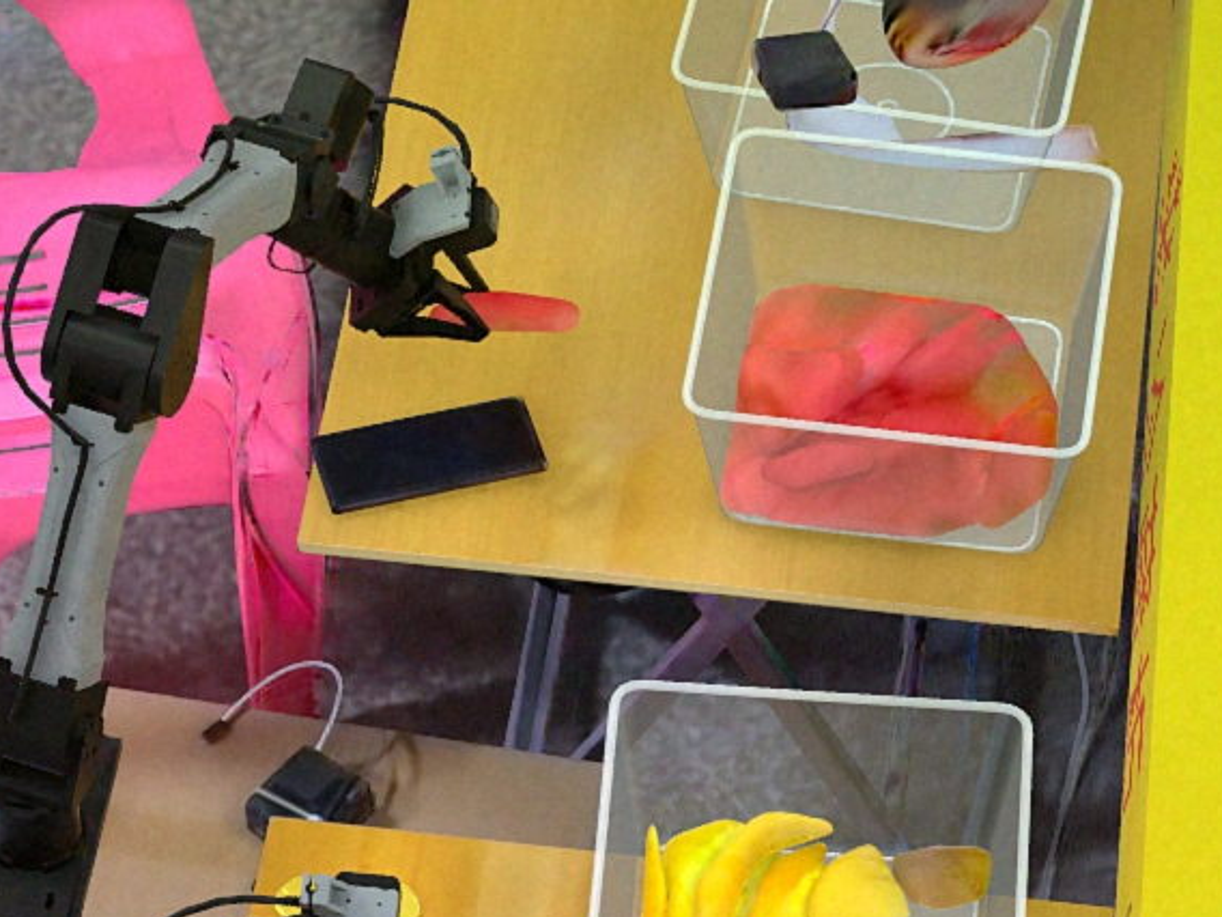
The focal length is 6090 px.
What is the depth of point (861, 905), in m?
4.246
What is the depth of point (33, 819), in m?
4.204
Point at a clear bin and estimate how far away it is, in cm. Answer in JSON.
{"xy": [1066, 231], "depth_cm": 454.9}
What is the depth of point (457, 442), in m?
4.491
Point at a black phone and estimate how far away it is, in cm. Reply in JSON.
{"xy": [474, 435], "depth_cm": 449.6}
